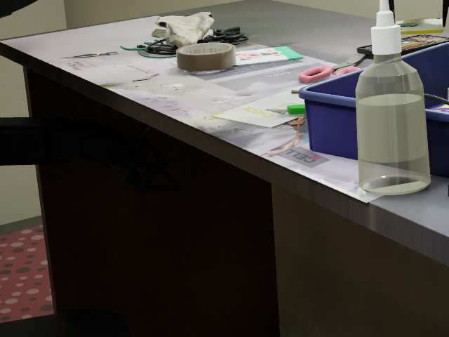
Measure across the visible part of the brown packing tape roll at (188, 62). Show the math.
True span ≈ 9.2 cm
Opposite edges: (176, 58), (235, 55)
Span in the image = √((235 − 176)² + (58 − 55)²) = 59 px
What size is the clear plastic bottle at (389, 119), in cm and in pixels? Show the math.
True span ≈ 13.8 cm
Opposite edges: (385, 54), (395, 195)
Span in the image = √((395 − 385)² + (195 − 54)²) = 141 px
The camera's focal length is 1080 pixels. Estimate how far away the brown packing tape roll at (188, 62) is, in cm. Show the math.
Depth = focal length × true span ÷ span in the image = 1080 × 9.2 ÷ 59 = 168.4 cm
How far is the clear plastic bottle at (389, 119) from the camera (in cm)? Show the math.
Depth = focal length × true span ÷ span in the image = 1080 × 13.8 ÷ 141 = 105.7 cm
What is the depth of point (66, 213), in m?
2.210
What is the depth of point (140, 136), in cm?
200.7
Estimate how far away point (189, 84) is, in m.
1.609
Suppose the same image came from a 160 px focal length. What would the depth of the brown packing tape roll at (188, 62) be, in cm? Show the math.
Depth = focal length × true span ÷ span in the image = 160 × 9.2 ÷ 59 = 24.9 cm
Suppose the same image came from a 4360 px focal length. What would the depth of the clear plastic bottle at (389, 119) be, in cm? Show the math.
Depth = focal length × true span ÷ span in the image = 4360 × 13.8 ÷ 141 = 426.7 cm
